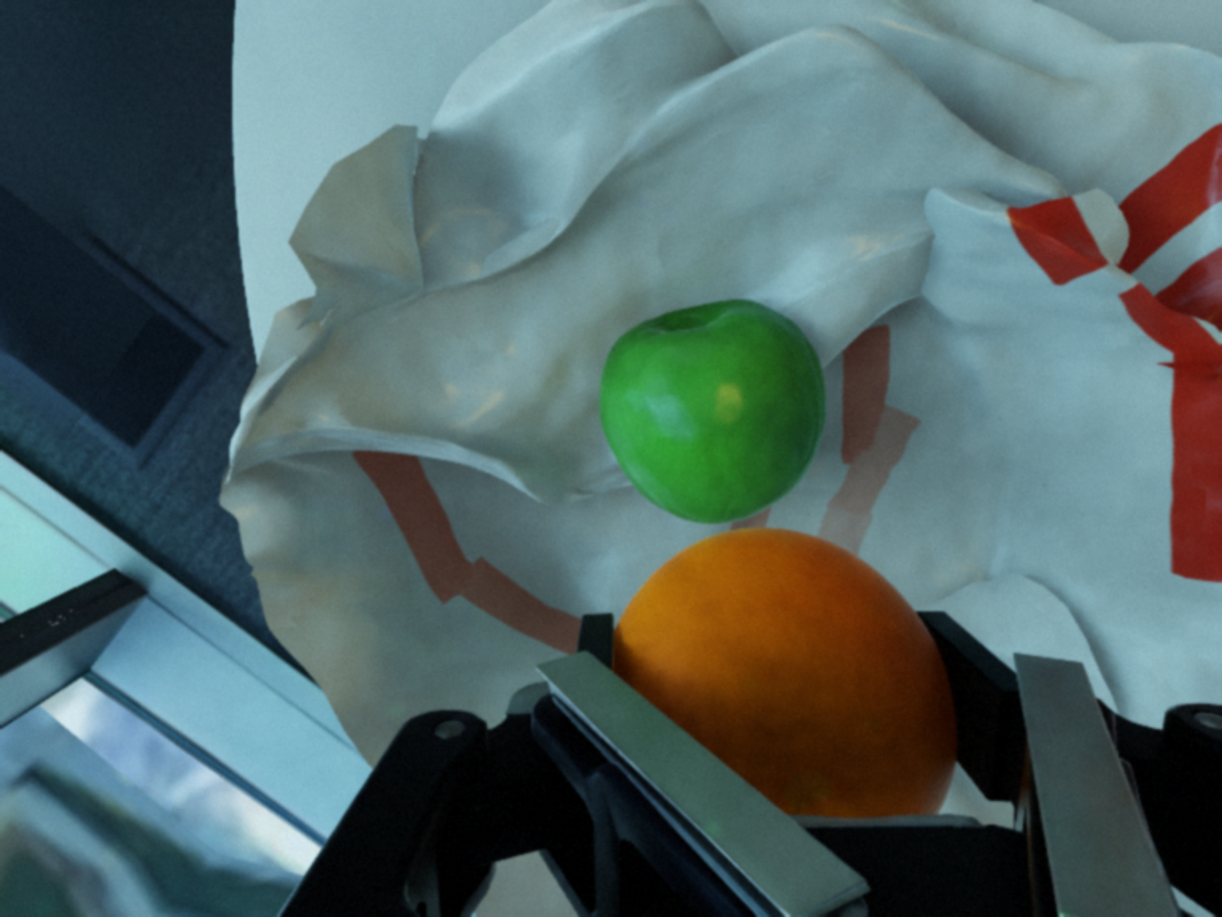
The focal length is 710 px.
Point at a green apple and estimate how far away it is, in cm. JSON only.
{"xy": [721, 379], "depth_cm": 21.3}
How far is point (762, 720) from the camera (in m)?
0.124
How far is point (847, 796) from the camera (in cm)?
12.5
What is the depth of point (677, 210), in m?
0.227
